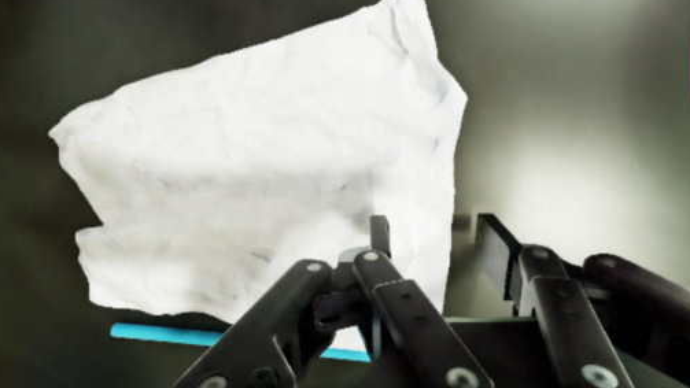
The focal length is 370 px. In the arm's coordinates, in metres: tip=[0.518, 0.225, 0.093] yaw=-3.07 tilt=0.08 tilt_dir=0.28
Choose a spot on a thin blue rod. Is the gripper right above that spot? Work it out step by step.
Thin blue rod: pixel (131, 332)
Where the gripper would land: (427, 226)
Error right in the picture ≈ -0.164 m
Error up in the picture ≈ -0.067 m
Picture right, in the arm's axes = (cos(yaw), sin(yaw)) = (cos(-3.07), sin(-3.07)) = (-0.997, -0.072)
Picture up, in the arm's axes = (-sin(yaw), cos(yaw)) = (0.072, -0.997)
Move = error right · picture right + error up · picture up = -0.164 · (-0.997, -0.072) + (-0.067) · (0.072, -0.997) = (0.159, 0.079) m
Target = tip + move = (0.518, 0.225) + (0.159, 0.079) = (0.677, 0.304) m
Distance to move = √(0.159² + 0.079²) = 0.178 m
Lined up (within 0.02 m)? 0.178 ≥ 0.02, so no
